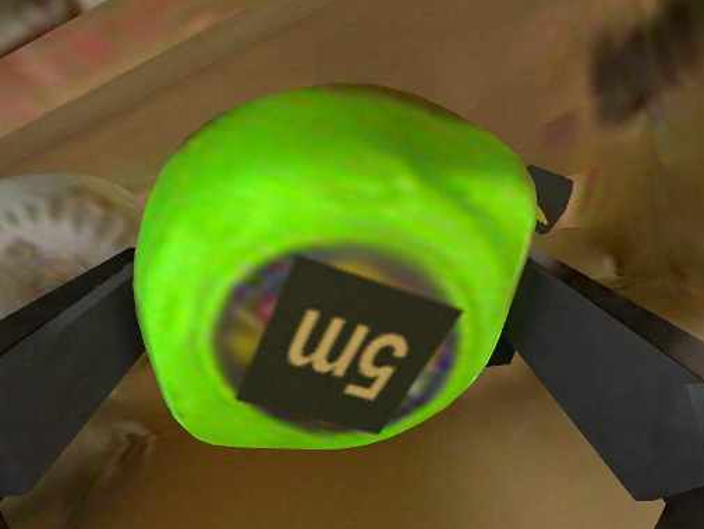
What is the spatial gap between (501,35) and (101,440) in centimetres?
14.5

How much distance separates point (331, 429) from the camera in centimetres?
7.0

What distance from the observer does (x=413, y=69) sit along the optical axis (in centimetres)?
7.2

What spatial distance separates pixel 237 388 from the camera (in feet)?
0.208

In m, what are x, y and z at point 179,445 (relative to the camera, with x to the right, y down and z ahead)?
(-0.049, 0.051, 0.101)

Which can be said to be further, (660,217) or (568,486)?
(660,217)

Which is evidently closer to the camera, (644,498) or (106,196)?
(644,498)

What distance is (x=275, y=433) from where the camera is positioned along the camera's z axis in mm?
69

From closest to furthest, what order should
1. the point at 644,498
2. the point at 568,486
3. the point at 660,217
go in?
1. the point at 644,498
2. the point at 568,486
3. the point at 660,217

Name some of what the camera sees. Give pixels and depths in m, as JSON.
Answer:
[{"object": "green tape measure", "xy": [296, 198], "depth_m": 0.050}]

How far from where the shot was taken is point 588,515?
6.0 centimetres

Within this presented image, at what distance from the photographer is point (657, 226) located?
0.298 feet

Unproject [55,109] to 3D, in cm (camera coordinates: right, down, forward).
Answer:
(-4.0, -2.1, 4.8)

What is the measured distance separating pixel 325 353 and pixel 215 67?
5.7 centimetres

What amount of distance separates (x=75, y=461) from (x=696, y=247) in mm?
163

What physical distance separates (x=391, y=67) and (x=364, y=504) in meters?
0.085

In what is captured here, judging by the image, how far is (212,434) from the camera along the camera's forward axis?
2.67 inches

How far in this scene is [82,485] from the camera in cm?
10.0
